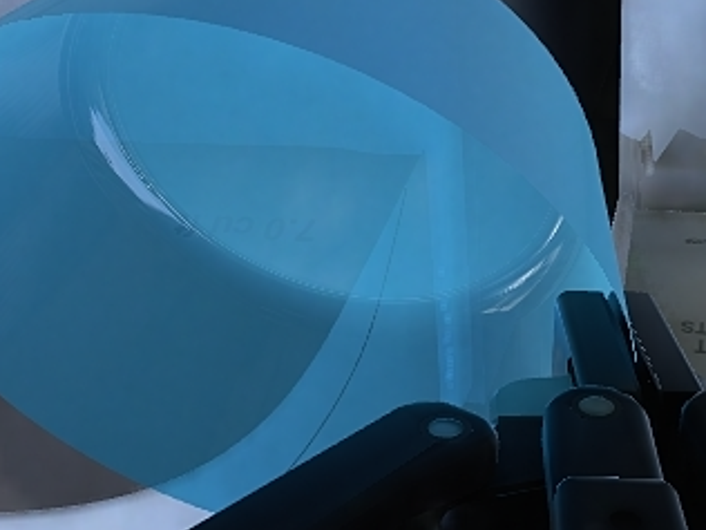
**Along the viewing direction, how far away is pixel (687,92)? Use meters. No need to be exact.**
0.38 meters

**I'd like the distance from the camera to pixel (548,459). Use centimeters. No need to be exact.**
12 centimeters

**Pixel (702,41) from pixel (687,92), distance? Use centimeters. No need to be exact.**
2 centimeters

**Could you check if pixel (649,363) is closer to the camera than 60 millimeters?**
no

